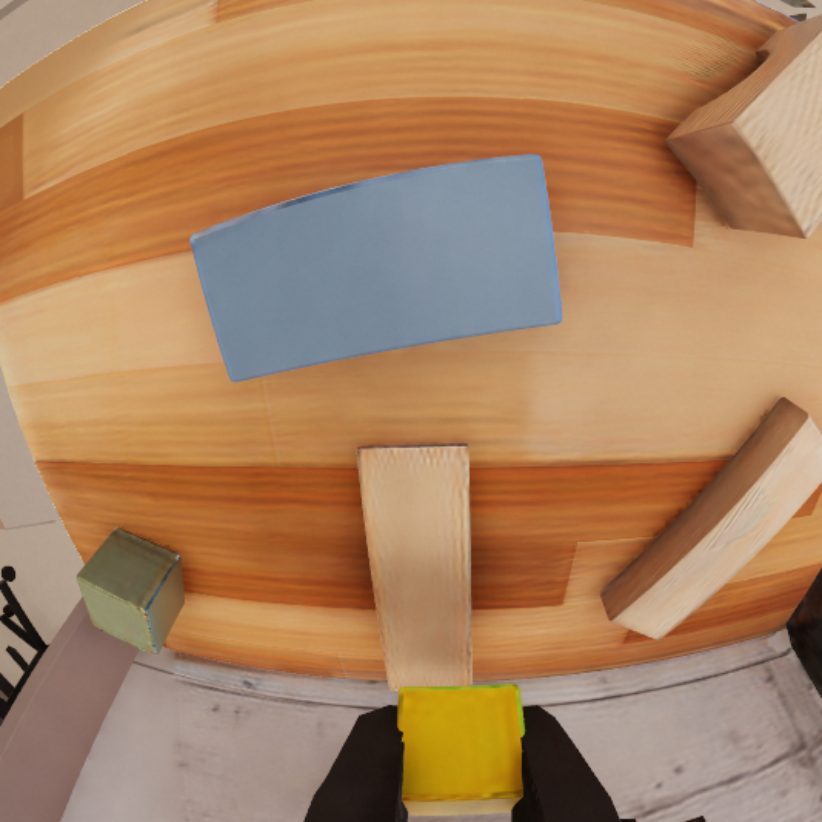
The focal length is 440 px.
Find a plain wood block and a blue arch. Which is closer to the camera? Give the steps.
Plain wood block: at (416, 607), depth ≈ 12.4 cm
Blue arch: at (291, 291), depth ≈ 6.8 cm
Compare the depths: 6.8 < 12.4
Answer: blue arch
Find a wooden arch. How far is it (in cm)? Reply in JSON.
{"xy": [787, 182], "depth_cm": 5.6}
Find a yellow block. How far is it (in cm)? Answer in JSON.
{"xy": [456, 767], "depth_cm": 7.4}
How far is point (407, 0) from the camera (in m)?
0.064
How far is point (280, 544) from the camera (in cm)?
13.1
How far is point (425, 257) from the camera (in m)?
0.066
